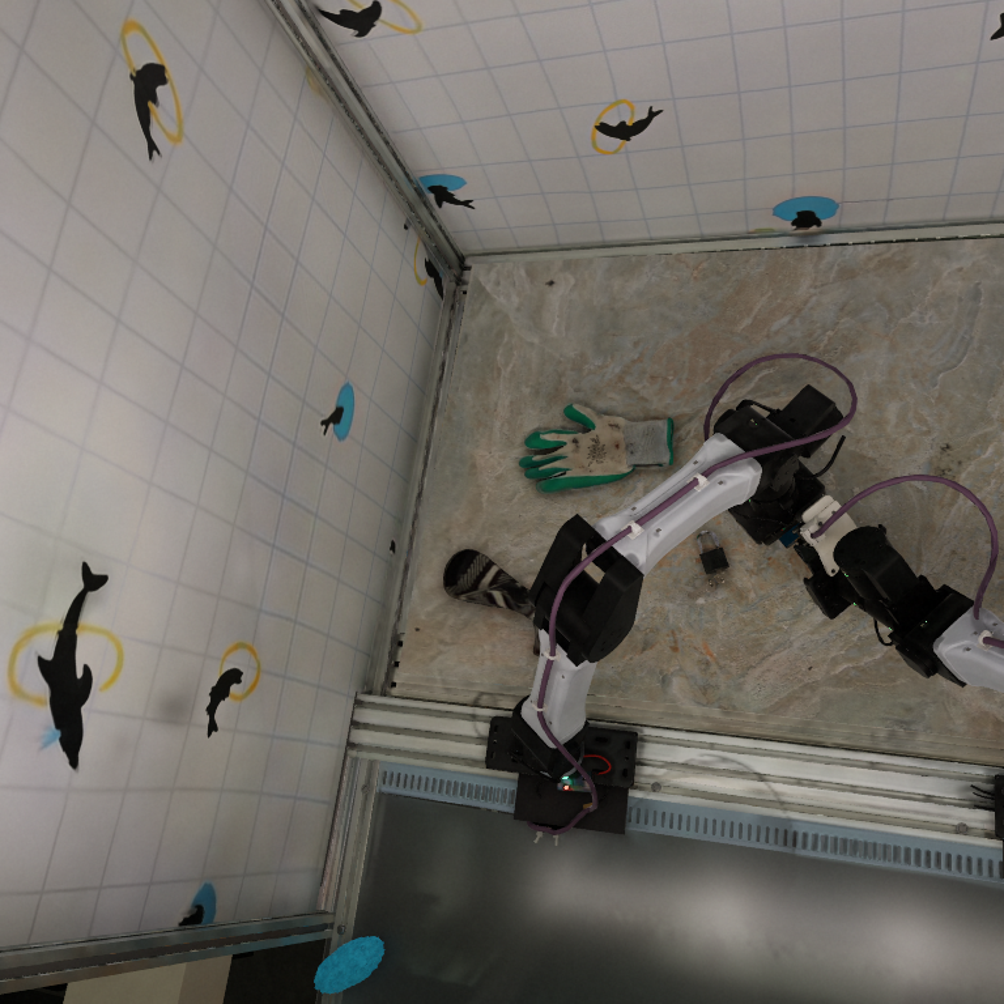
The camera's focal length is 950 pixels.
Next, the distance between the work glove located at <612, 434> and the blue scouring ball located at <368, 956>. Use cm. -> 77 cm
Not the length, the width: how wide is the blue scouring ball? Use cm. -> 5 cm
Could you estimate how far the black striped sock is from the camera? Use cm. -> 136 cm
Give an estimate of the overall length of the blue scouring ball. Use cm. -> 10 cm
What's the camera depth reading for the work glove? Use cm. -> 136 cm
